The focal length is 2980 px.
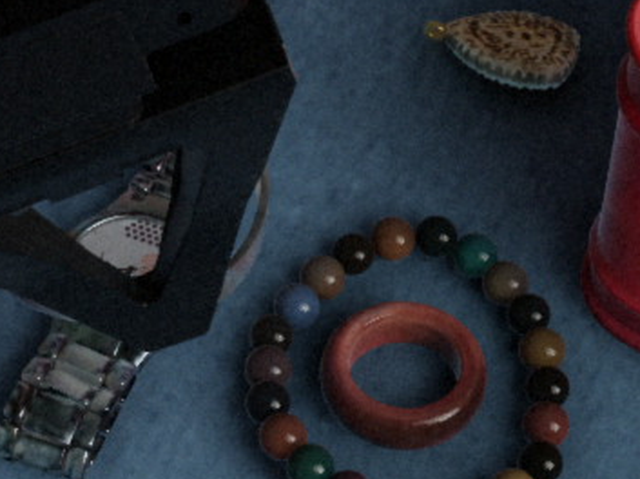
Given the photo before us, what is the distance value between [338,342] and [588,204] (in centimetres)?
6.3

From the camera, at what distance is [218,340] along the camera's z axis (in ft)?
1.773

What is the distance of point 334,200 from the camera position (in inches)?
22.12

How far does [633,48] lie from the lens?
494 mm

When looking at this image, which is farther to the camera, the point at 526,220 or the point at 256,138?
the point at 526,220

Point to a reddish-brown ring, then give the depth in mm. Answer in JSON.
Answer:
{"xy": [463, 410], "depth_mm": 524}

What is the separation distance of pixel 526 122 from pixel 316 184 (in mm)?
44

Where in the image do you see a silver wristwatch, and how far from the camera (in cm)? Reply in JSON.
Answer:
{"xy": [64, 441], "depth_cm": 51.8}

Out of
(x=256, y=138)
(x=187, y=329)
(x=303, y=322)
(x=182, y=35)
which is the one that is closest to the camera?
(x=182, y=35)

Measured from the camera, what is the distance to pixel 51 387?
0.521m

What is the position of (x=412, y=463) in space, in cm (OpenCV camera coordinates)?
(1.6, 3.9, 52.5)

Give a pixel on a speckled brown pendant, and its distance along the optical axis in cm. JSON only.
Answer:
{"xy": [548, 51], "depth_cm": 57.7}

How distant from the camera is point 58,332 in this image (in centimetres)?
53.3

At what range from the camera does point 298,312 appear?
53.7 centimetres

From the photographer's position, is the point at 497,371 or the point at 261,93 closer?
the point at 261,93

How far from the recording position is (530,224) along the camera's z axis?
560 millimetres

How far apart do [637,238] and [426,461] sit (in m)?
0.054

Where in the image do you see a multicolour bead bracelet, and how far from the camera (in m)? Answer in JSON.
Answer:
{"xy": [470, 254], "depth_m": 0.546}

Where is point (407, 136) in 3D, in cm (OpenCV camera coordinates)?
(1.7, -2.0, 57.2)

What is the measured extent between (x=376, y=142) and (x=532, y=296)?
0.051 m

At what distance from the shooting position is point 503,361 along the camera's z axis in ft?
1.772
